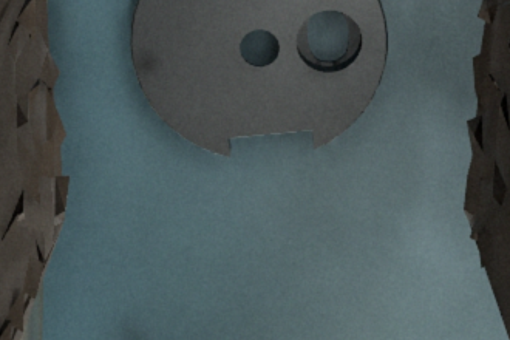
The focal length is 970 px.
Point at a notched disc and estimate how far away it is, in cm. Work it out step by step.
Location: (178, 28)
Edges: (131, 52), (386, 26)
Size in pixels = sqrt((386 - 131)^2 + (52 - 26)^2) = 256 px
Physical size: about 2.4 cm
Depth = focal length * physical size / size in pixels = 970 * 2.4 / 256 = 9.1 cm
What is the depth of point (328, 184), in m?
0.102
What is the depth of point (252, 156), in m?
0.100
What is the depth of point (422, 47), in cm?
9.6
